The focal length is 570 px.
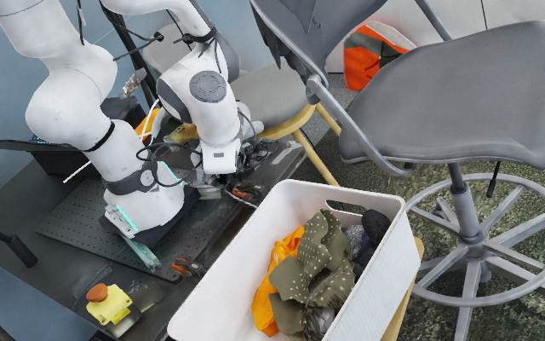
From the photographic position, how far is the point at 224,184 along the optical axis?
1.300 m

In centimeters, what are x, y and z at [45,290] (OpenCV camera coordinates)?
(-53.7, 28.3, 135.3)

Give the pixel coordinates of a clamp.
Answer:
(188, 265)

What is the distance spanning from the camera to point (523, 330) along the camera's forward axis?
5.337 feet

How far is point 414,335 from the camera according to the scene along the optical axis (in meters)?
1.748

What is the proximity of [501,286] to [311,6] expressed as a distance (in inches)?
42.35

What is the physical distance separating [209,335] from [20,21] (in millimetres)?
644

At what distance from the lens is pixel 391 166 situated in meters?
1.224

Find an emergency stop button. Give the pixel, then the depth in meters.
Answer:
(111, 303), 1.102 meters

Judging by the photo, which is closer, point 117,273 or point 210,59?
point 210,59

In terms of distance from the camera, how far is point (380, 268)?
0.931m

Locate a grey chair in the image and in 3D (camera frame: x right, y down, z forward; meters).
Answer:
(473, 106), at (0.442, -0.141, 1.255)

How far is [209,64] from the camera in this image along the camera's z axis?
3.672ft

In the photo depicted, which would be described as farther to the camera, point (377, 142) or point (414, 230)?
point (414, 230)

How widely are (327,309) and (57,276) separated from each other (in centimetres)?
74.0

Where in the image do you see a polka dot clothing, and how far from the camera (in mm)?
(320, 230), 1070 mm

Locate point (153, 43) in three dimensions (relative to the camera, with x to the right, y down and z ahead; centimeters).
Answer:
(-46.9, -49.9, 225.7)

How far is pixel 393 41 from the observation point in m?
2.721

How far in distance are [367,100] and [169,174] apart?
1.753ft

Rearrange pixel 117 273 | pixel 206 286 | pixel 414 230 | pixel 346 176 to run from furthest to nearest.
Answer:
1. pixel 346 176
2. pixel 414 230
3. pixel 117 273
4. pixel 206 286

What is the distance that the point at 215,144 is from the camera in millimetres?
1131
